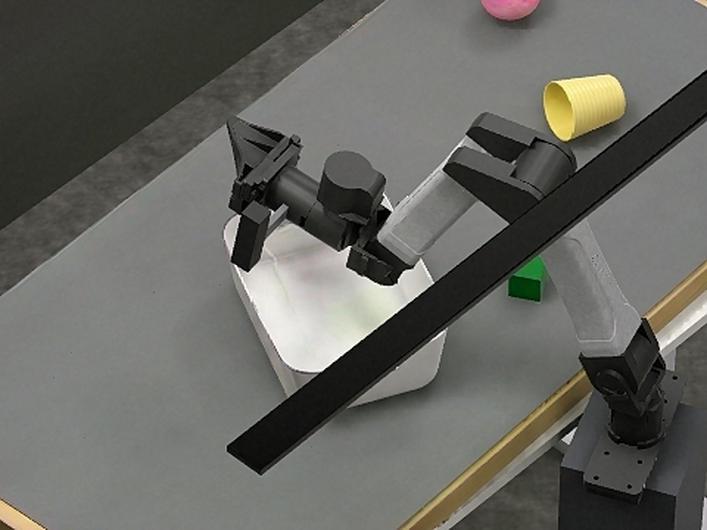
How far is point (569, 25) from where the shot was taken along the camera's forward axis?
481.1 cm

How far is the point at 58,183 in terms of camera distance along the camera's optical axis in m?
5.707

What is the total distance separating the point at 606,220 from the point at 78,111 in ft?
4.354

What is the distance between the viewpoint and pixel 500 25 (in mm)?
4813

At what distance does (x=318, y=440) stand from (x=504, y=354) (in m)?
0.258

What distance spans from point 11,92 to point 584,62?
1.092 meters

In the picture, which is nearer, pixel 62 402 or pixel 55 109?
pixel 62 402

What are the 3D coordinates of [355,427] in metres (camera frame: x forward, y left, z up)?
(4.326, -0.003, -0.190)

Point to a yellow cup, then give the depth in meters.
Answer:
(563,102), 4.680 meters

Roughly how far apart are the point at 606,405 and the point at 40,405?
0.665m

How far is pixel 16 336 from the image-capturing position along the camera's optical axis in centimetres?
443.8

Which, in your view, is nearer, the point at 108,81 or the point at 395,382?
the point at 395,382

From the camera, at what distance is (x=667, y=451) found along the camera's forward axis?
4295mm

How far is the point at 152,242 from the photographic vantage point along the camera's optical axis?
4.545 m

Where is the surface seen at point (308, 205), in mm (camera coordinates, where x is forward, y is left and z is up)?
(4271, 52, 69)

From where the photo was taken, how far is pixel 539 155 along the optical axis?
4.082 m

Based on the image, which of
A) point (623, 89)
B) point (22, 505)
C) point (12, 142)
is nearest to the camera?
point (22, 505)

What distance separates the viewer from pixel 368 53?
4779 millimetres
